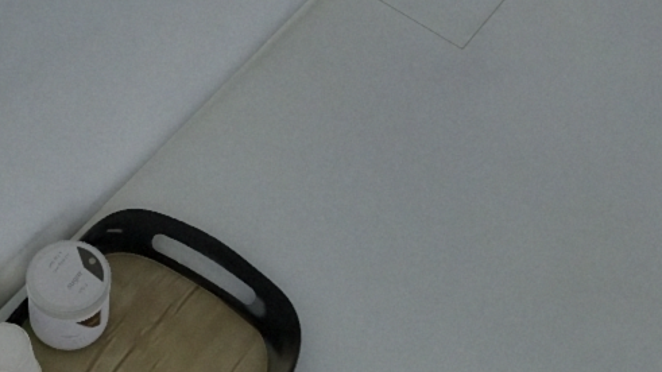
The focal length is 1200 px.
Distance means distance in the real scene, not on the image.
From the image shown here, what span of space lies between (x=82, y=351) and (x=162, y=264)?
0.136 meters

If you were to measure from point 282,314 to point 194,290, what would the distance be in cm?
10.7

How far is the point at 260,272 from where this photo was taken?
4.312ft

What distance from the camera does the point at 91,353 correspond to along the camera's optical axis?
1272 mm

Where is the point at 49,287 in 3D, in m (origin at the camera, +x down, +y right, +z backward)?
(0.104, -0.287, -1.208)

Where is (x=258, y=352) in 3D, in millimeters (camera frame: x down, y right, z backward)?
(180, -79, -1307)

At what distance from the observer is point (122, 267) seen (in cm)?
133.4

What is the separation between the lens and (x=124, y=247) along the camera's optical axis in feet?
4.396

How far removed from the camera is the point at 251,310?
1.320 meters

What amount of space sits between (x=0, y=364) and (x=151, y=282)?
25.8 cm

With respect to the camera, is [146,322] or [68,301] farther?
[146,322]

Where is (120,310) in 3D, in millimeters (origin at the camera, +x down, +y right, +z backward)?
(137, -230, -1305)

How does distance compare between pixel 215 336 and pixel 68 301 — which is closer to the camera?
pixel 68 301

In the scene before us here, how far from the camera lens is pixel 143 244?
52.69 inches

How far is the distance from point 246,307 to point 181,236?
107 millimetres

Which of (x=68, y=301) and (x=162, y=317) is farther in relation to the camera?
(x=162, y=317)

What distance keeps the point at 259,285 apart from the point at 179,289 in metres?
0.092

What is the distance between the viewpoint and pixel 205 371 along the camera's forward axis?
1.284 metres

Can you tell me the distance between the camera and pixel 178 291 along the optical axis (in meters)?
1.330

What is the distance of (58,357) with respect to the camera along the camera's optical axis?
126.3 centimetres

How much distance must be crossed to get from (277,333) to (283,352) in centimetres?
2.5
